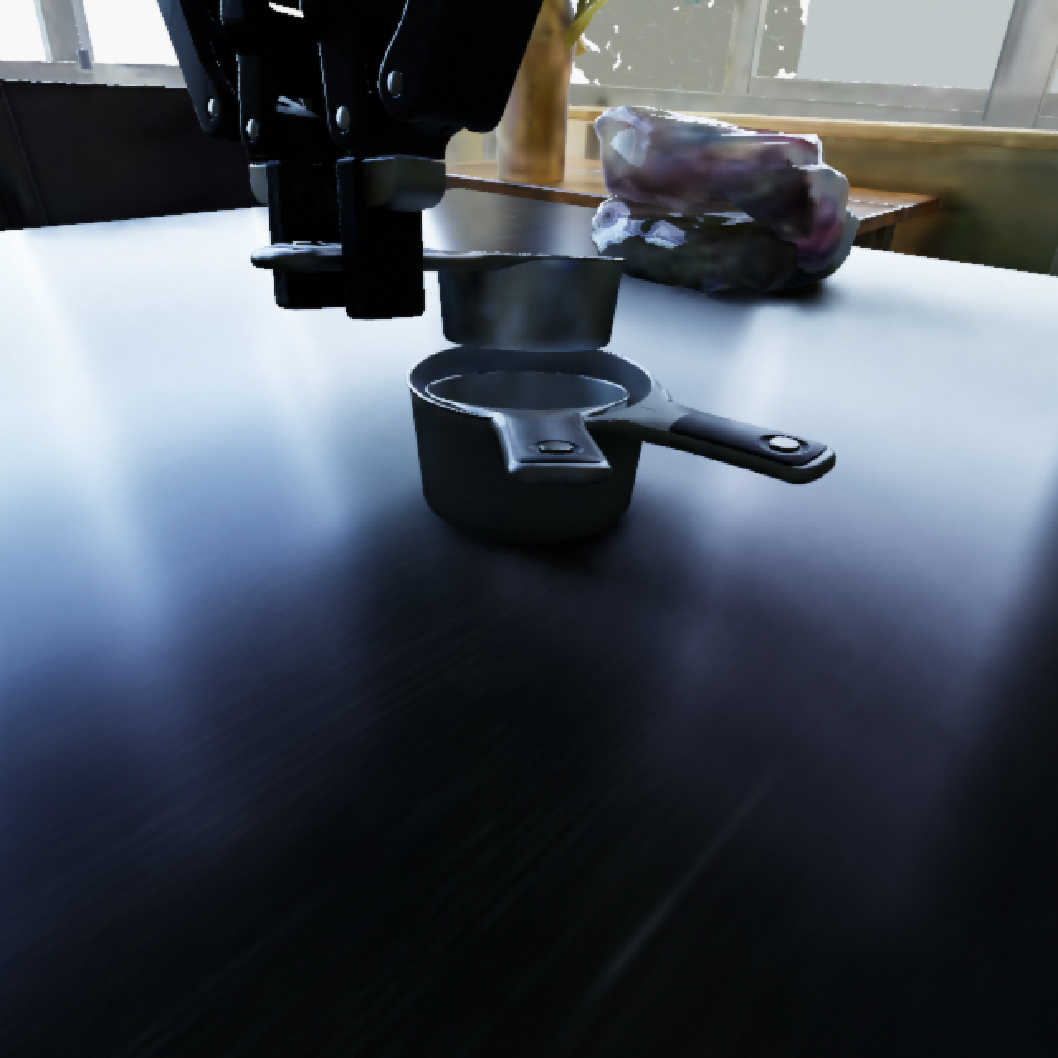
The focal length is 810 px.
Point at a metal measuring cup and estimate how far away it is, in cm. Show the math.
Pixel: (556, 290)
Endpoints: (439, 298), (616, 306)
Size in pixels = √((616 − 439)² + (306 − 298)²) = 177 px
Real size ≈ 5.8 cm
Distance from the camera = focal length × real size / size in pixels = 810 × 5.8 / 177 = 26.5 cm
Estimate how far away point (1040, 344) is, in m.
0.51
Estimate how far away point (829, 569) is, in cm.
26.4
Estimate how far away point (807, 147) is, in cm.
54.1
